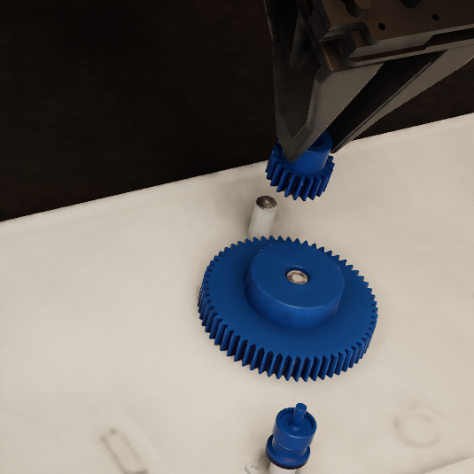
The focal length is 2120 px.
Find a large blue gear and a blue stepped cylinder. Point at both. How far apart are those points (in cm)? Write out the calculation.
Large blue gear: at (232, 286), depth ≈ 73.3 cm
Blue stepped cylinder: at (286, 437), depth ≈ 66.5 cm
Difference across the image ≈ 5.0 cm
Depth difference = 73.3 - 66.5 = 6.8 cm
Distance = √(difference across the image² + depth difference²) = √(5.0² + 6.8²) = 8.4 cm
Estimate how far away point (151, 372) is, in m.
0.708
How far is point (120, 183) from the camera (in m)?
0.785
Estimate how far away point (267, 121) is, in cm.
83.2
